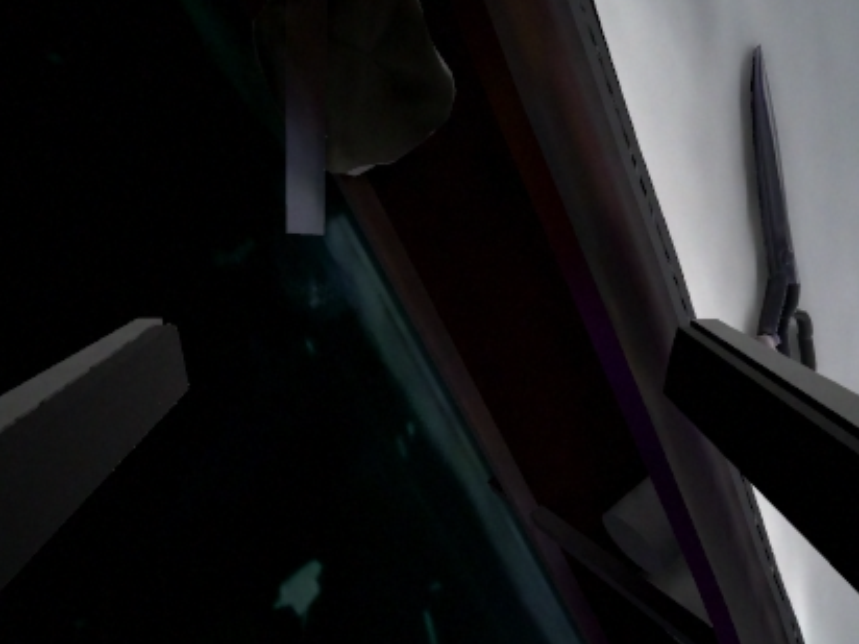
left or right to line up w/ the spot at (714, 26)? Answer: right
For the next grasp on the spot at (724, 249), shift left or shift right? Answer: right
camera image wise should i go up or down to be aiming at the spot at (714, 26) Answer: up
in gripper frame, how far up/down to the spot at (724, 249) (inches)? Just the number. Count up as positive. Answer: -1.7
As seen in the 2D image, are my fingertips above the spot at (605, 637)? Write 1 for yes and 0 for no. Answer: 1
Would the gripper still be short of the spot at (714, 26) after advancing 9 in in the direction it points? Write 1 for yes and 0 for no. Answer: 1
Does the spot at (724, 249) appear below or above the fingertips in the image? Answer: above
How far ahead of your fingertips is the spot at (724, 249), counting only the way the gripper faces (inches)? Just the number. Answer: 12.5
